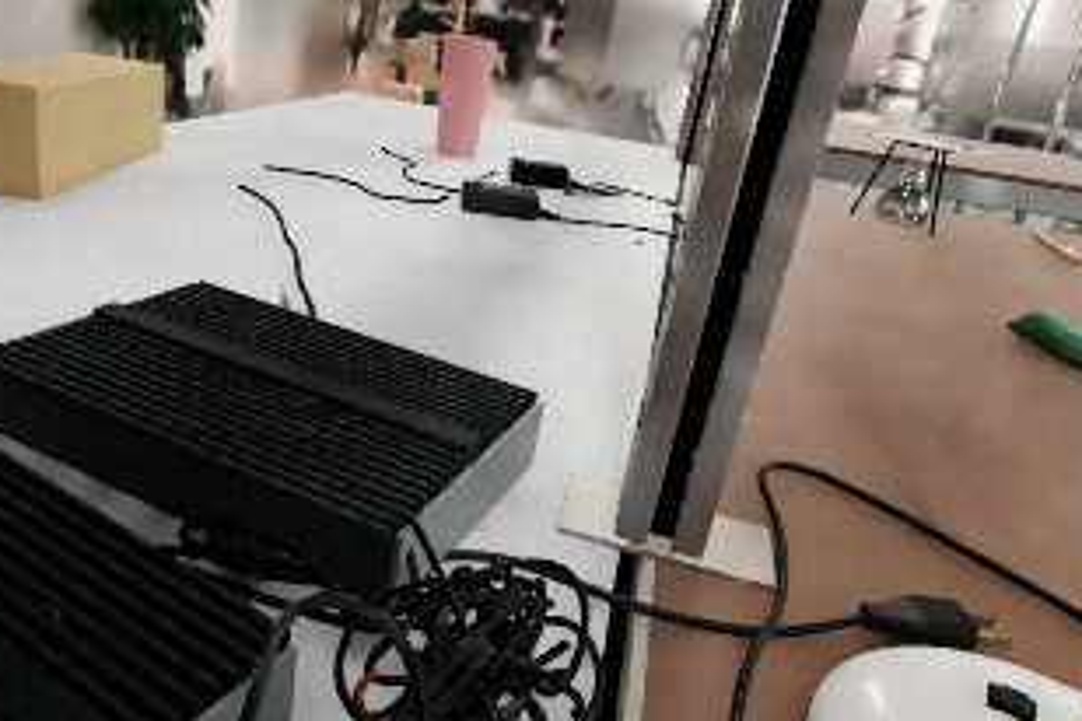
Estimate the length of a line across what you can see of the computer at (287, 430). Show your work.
Real span ≈ 23.7 cm
Opposite edges: (14, 339), (496, 500)
Apparent span = √((496 - 14)² + (500 - 339)²) = 508 px
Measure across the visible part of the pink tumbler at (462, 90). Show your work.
Real span ≈ 16.3 cm
Opposite edges: (452, 156), (471, 39)
Apparent span = √((471 - 452)² + (156 - 39)²) = 119 px
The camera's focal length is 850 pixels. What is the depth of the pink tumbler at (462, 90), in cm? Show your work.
Depth = focal length · real span / apparent span = 850 · 16.3 / 119 = 116.4 cm
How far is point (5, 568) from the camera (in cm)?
25.9
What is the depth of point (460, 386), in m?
0.42
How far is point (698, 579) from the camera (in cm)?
37.3
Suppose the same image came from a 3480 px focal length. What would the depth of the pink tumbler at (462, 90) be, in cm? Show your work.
Depth = focal length · real span / apparent span = 3480 · 16.3 / 119 = 476.7 cm
